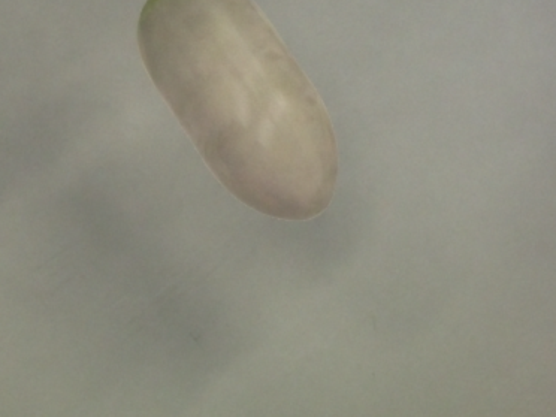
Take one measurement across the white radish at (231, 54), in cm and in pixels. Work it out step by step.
Real size: about 5.8 cm
Edge pixels: (162, 100), (273, 27)
Apparent size = sqrt((273 - 162)^2 + (100 - 27)^2) = 133 px
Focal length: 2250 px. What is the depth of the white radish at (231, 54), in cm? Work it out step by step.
Distance from the camera = focal length * real size / apparent size = 2250 * 5.8 / 133 = 98.1 cm
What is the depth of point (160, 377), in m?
1.043
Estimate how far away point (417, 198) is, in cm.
109.2
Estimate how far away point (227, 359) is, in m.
1.047
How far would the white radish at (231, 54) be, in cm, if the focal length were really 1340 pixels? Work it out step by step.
Distance from the camera = focal length * real size / apparent size = 1340 * 5.8 / 133 = 58.4 cm
